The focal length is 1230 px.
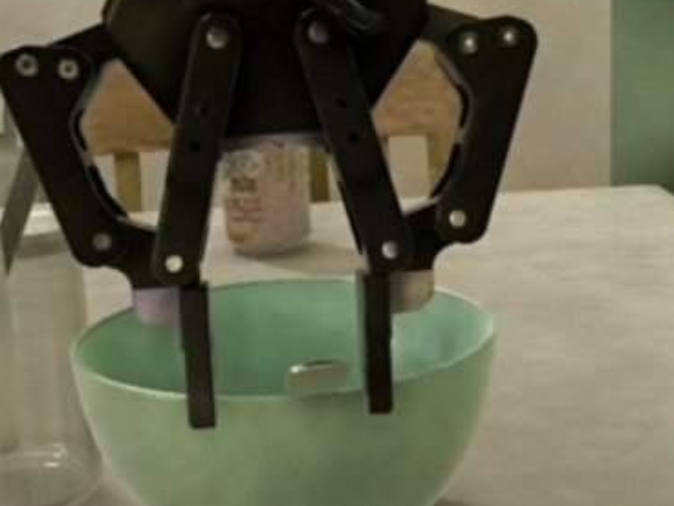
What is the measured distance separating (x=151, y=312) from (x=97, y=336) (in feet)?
0.459

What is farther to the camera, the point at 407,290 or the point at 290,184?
the point at 290,184

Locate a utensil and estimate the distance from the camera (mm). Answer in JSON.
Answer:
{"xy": [312, 385], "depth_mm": 324}

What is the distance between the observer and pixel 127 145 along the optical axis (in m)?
1.179

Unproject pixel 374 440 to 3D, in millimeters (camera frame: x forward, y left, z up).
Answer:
(374, -11, -57)

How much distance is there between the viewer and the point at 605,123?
1.905 m

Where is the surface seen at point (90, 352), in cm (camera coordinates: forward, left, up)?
(44.4, 8.9, -3.6)

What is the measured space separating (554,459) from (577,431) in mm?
33

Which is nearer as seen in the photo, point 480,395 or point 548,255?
point 480,395

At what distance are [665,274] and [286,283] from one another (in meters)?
0.365

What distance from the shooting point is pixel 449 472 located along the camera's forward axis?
409mm

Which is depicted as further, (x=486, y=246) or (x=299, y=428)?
(x=486, y=246)

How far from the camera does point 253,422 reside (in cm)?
36.5

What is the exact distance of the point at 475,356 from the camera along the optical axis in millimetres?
395

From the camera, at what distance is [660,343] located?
2.122 feet

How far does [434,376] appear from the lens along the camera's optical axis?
0.380 meters

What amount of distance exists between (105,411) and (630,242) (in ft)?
1.862

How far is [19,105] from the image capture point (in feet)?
1.009
